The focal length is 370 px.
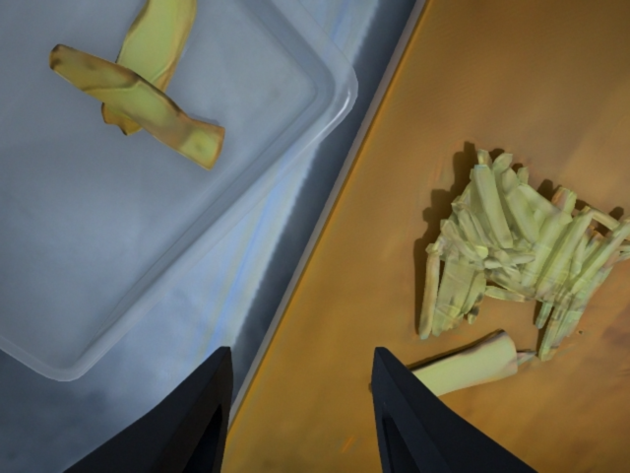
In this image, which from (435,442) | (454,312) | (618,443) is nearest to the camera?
(435,442)

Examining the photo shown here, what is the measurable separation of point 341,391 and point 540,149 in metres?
0.159

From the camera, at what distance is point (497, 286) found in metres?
0.188

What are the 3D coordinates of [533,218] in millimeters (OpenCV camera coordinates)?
(94, -8, 162)

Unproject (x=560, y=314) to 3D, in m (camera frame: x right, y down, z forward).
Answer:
(0.123, 0.039, 0.187)

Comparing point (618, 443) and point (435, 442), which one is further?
point (618, 443)

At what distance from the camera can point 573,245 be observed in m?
0.170

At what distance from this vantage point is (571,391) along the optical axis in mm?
212

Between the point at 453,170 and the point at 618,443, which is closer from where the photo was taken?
the point at 453,170

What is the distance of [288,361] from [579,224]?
0.155 m

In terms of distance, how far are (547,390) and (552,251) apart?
0.298 feet

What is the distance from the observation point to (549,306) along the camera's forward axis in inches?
7.34

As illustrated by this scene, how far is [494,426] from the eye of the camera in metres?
0.222

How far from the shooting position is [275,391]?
0.212 metres

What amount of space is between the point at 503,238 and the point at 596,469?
0.620 ft

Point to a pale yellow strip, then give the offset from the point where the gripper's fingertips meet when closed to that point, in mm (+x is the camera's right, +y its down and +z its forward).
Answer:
[496,226], offset (81, -41, 52)

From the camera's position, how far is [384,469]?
0.093 m

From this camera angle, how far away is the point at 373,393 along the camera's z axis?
0.348 ft
